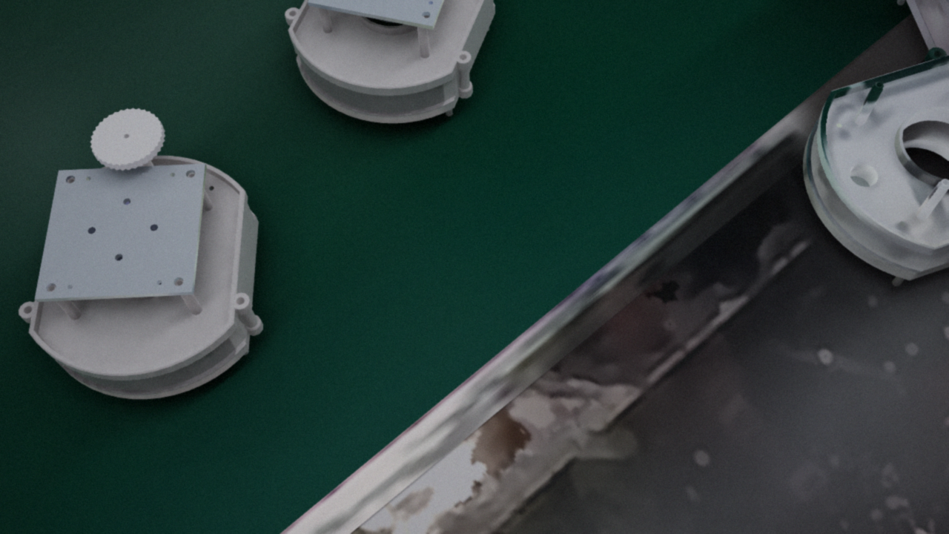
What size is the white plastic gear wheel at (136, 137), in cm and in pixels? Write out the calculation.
True span: about 2.0 cm
Edges: (91, 144), (163, 133)
Span in pixels = sqrt((163 - 91)^2 + (144 - 133)^2) = 73 px
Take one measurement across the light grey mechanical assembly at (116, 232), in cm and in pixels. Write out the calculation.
True span: about 4.2 cm
Edges: (45, 236), (200, 229)
Span in pixels = sqrt((200 - 45)^2 + (236 - 229)^2) = 155 px
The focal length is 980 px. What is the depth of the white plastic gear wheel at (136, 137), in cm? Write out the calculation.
Distance from the camera = focal length * true span / span in pixels = 980 * 2.0 / 73 = 26.8 cm
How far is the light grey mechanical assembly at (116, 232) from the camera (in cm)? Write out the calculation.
Distance from the camera = focal length * true span / span in pixels = 980 * 4.2 / 155 = 26.6 cm
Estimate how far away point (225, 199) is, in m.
0.295
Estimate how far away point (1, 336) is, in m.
0.304
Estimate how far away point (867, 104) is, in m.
0.280
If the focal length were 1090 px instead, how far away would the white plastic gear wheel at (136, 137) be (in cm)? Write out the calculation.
Distance from the camera = focal length * true span / span in pixels = 1090 * 2.0 / 73 = 29.9 cm
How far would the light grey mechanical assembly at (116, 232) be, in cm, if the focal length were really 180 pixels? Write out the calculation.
Distance from the camera = focal length * true span / span in pixels = 180 * 4.2 / 155 = 4.9 cm
